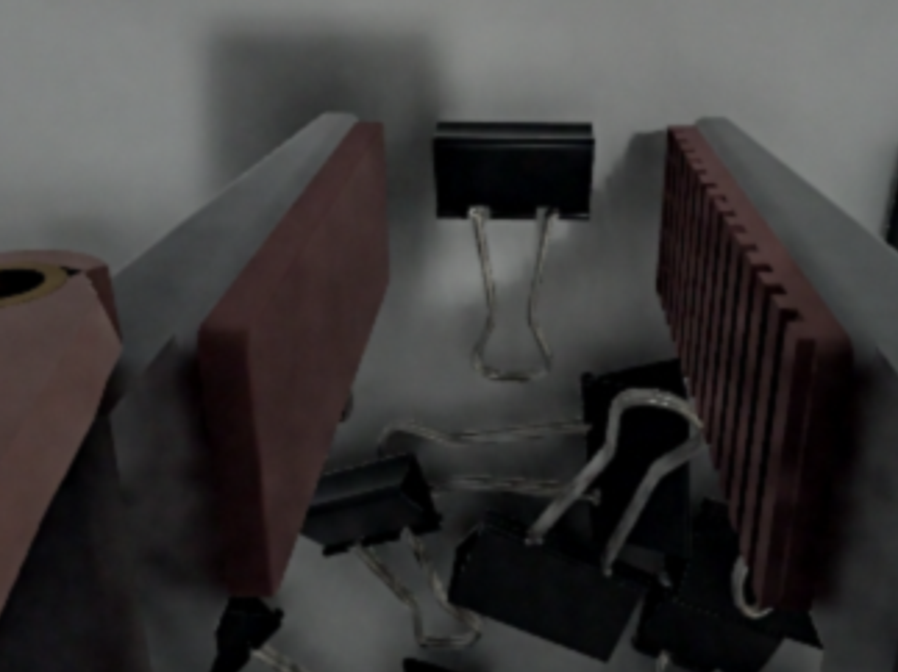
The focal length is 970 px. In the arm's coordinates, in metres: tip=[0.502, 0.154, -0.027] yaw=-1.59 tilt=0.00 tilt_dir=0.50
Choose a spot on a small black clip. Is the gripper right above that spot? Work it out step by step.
Small black clip: pixel (549, 159)
Spot straight below the gripper: (524, 189)
Gap right in the image ≈ 0.003 m
Gap up in the image ≈ 0.005 m
Image right, in the arm's axes = (cos(yaw), sin(yaw)) = (cos(-1.59), sin(-1.59)) = (-0.019, -1.000)
Image up, in the arm's axes = (-sin(yaw), cos(yaw)) = (1.000, -0.019)
Move = gap right · image right + gap up · image up = 0.003 · (-0.019, -1.000) + 0.005 · (1.000, -0.019) = (0.005, -0.003) m
New position = tip + move = (0.502, 0.154) + (0.005, -0.003) = (0.507, 0.151) m
Distance to move = √(0.005² + (-0.003)²) = 0.006 m
Lined up (within 0.02 m)? 0.006 < 0.02, so yes
